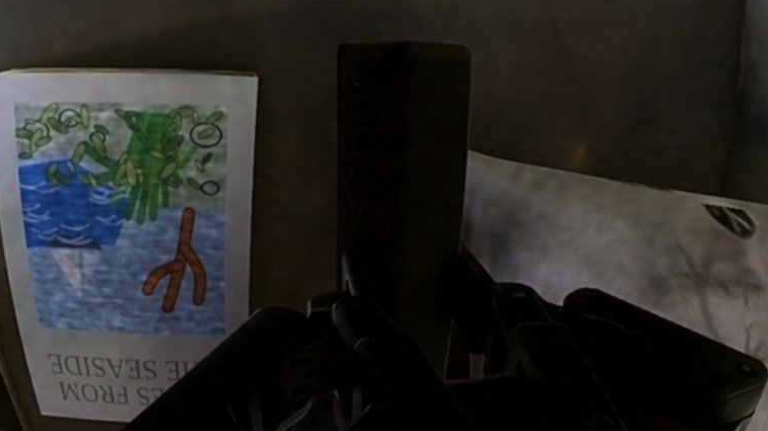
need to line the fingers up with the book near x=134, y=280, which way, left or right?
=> left
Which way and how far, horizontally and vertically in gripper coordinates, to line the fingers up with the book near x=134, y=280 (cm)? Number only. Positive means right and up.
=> (-11.8, -3.3)
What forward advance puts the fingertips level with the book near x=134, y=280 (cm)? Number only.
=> 6.4
